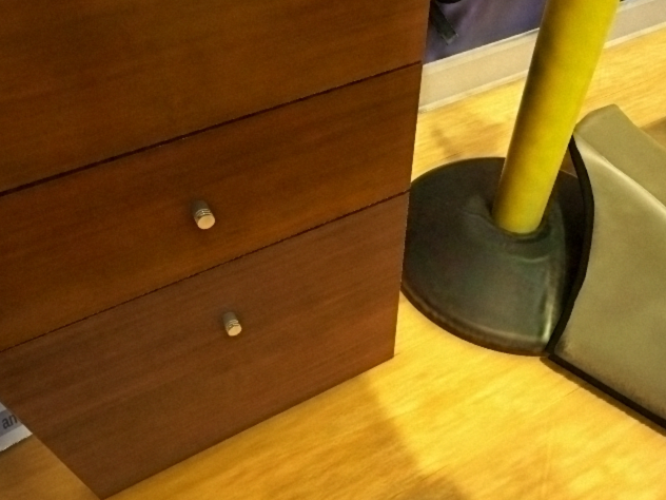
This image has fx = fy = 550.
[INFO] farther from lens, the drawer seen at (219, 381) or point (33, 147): The drawer seen at (219, 381).
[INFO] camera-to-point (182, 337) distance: 450 mm.
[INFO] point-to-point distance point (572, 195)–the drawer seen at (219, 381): 557 mm.
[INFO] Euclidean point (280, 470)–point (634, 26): 1128 mm.
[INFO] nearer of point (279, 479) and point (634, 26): Point (279, 479).
